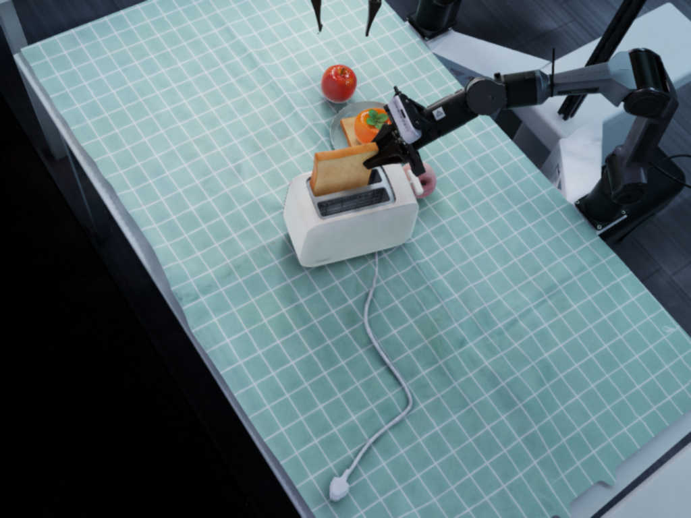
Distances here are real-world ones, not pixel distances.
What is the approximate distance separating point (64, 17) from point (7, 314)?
1121mm

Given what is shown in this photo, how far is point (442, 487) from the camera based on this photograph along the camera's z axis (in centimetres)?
125.6

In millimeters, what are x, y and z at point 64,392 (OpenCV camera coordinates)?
(-757, 361, 1995)

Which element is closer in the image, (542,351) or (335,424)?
(335,424)

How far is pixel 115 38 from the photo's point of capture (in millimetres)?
1612

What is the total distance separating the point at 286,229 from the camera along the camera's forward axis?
1.447m

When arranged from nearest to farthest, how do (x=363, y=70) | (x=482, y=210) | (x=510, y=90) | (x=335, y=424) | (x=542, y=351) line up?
(x=510, y=90), (x=335, y=424), (x=542, y=351), (x=482, y=210), (x=363, y=70)

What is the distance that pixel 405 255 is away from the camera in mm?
1444

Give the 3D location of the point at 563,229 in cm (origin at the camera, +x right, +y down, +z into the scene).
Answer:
(44.8, -6.0, 152.6)

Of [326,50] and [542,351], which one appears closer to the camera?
[542,351]

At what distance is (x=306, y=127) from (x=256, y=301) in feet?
1.344

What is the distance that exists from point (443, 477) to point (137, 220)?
733mm

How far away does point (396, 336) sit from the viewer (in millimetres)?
1373

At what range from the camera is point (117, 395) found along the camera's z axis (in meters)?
2.009

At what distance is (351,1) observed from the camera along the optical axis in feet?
5.737

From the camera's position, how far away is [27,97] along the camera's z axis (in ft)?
7.923

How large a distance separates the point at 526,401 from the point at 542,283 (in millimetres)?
256
